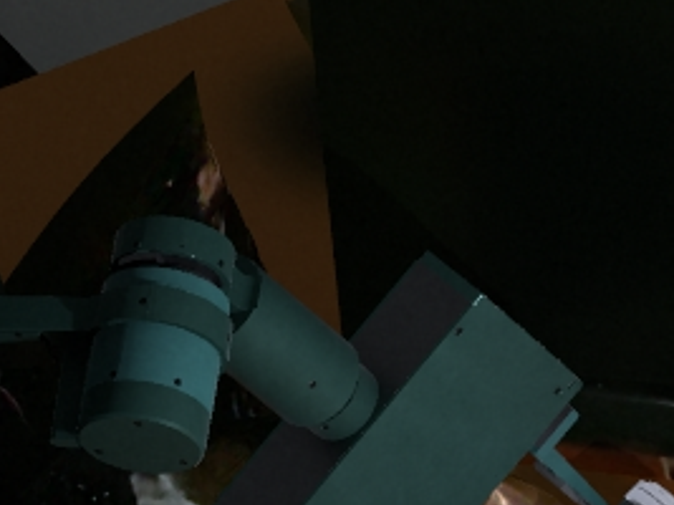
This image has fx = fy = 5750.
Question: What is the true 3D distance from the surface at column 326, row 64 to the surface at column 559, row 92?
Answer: From the surface at column 326, row 64 to the surface at column 559, row 92 it is 0.4 feet.

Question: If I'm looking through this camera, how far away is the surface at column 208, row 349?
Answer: The estimated depth of the surface at column 208, row 349 from the camera is 7.8 feet.

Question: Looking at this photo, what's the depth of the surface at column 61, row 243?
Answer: From where the picture was taken, the surface at column 61, row 243 is about 9.4 feet away.

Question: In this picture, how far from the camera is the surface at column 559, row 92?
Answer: The distance between the lens and the surface at column 559, row 92 is 8.5 feet.

